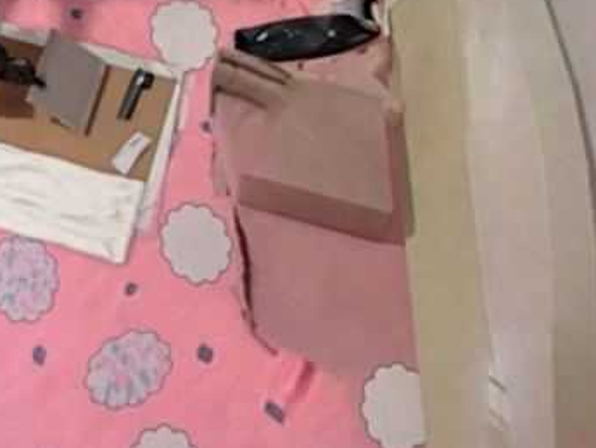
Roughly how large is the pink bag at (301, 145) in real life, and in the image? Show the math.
True span ≈ 45.6 cm
Opposite edges: (211, 120), (390, 170)
Span in pixels = sqrt((390 - 211)^2 + (170 - 120)^2) = 186 px
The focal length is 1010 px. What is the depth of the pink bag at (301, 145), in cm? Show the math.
Distance from the camera = focal length * true span / span in pixels = 1010 * 45.6 / 186 = 247.6 cm
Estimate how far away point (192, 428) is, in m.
2.356
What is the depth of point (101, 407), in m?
2.365
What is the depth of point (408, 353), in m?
2.423
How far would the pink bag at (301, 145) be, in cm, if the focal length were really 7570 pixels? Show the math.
Distance from the camera = focal length * true span / span in pixels = 7570 * 45.6 / 186 = 1855.9 cm
